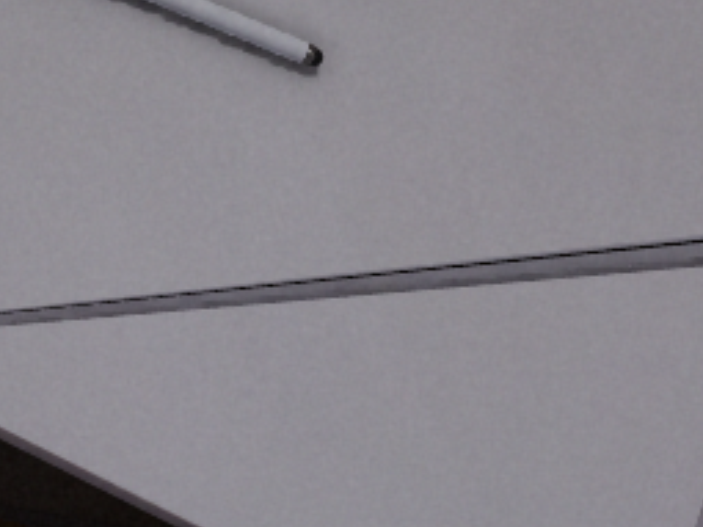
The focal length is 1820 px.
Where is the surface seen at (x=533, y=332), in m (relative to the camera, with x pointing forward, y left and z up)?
(0.771, -0.077, -0.029)

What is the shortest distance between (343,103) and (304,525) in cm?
16.7

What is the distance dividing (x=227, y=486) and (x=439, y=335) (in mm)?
115

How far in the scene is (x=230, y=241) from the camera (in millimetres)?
695

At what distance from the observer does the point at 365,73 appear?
0.732 metres

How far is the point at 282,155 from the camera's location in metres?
0.709

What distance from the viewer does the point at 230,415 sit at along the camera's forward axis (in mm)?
691

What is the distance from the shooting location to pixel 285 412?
70.4cm

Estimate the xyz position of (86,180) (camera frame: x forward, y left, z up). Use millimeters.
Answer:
(664, 97, 30)

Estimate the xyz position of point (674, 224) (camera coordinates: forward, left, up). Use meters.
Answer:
(0.816, -0.143, 0.017)

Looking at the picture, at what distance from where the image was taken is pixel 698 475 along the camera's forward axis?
0.816 meters

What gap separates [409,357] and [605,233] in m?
0.116

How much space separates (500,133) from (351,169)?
7.6cm

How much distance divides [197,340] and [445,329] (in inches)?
4.51

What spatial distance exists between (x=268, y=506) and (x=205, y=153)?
138mm

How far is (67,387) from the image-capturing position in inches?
25.81

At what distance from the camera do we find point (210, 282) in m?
0.689

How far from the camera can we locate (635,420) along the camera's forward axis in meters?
0.798
